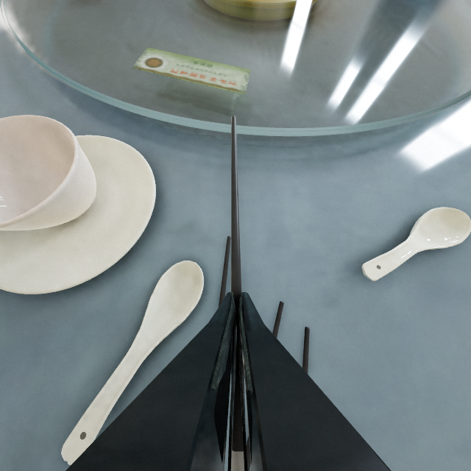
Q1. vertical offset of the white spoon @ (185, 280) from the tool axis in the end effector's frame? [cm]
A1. 2.2 cm down.

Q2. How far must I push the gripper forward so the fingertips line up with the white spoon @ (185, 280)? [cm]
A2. 4.9 cm.

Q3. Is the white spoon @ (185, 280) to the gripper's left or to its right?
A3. Left.

